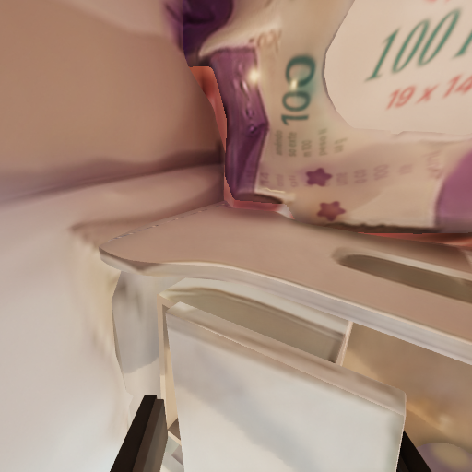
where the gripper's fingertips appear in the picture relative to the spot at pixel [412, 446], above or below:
Above
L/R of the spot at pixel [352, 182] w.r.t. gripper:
Right
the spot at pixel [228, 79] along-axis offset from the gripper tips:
0.060 m
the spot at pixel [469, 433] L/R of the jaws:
Right
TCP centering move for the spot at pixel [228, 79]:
Left: 0.014 m; up: 0.128 m
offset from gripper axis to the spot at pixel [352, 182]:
Right: 0.047 m; up: 0.081 m
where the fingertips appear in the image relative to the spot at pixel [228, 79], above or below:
Below
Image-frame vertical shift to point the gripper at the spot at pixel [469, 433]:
Down
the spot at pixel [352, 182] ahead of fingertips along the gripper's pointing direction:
0.045 m
